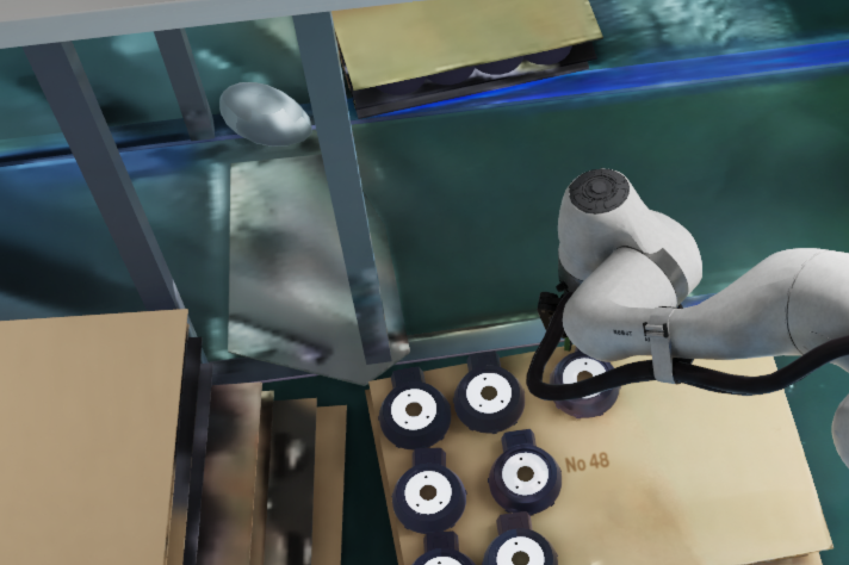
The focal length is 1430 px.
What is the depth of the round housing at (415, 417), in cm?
185.9
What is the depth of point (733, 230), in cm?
212.7
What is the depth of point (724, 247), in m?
2.11
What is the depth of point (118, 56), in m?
2.24
